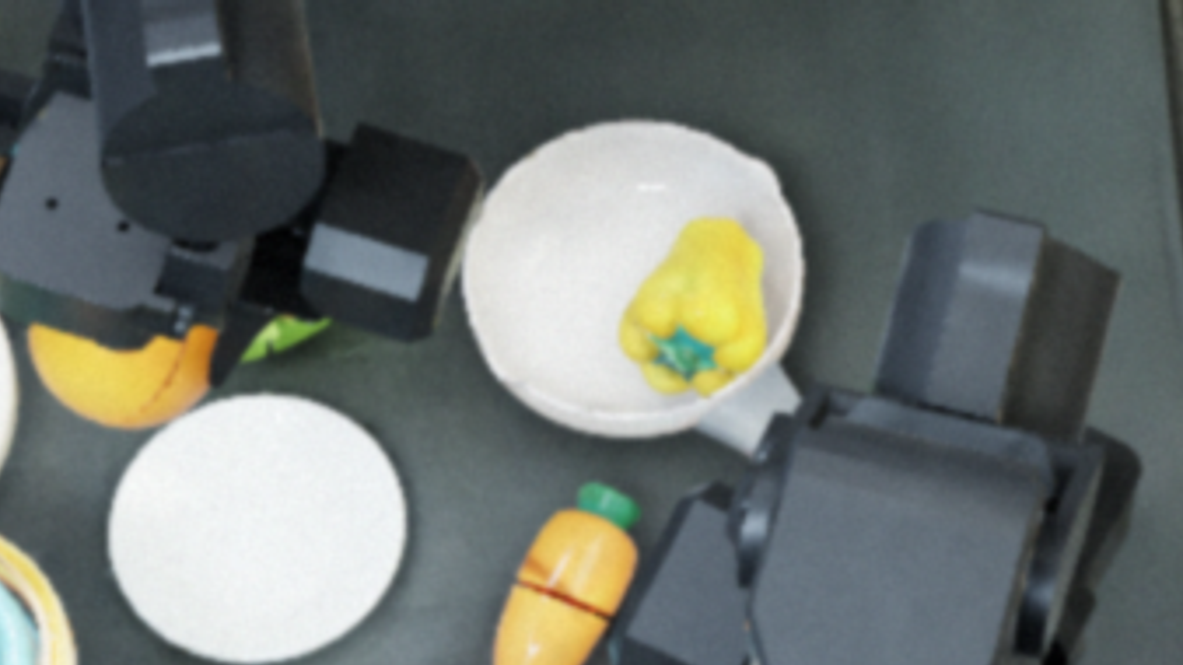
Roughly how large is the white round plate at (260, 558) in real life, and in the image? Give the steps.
Actual size: about 10.1 cm
Edges: (109, 528), (405, 528)
Size in the image = 405 - 109 = 296 px
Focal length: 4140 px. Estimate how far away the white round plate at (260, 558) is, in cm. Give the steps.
Depth = focal length * actual size / size in the image = 4140 * 10.1 / 296 = 141.3 cm
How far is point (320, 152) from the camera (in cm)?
106.8
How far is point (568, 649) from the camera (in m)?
1.394
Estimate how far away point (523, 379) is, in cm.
144.9
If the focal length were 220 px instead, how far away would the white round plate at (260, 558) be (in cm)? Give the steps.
Depth = focal length * actual size / size in the image = 220 * 10.1 / 296 = 7.5 cm
